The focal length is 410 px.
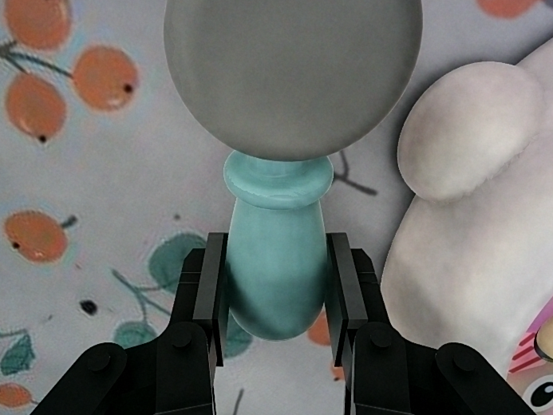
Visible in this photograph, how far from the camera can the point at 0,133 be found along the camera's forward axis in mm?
152

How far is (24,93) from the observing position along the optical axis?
14.6 cm

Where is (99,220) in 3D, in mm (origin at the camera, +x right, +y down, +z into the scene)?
(-74, 5, 170)

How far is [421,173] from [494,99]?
3.2 centimetres

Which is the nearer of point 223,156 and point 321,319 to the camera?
point 223,156

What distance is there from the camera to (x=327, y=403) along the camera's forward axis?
0.738ft

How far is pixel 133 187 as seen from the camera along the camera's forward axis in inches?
6.45

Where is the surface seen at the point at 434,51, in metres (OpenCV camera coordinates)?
(0.055, -0.055, 0.146)

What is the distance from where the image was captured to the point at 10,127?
0.496 ft

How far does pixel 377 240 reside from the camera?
0.180 metres

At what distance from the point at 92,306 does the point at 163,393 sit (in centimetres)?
11.7

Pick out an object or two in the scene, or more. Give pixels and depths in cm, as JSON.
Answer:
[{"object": "light blue toy hammer", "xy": [293, 72], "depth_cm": 5.5}]

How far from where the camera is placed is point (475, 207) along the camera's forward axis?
0.453 ft

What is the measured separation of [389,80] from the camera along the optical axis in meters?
0.057

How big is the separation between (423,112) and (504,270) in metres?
0.059

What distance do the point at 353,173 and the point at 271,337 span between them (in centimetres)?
7.2

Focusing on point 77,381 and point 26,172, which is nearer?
point 77,381
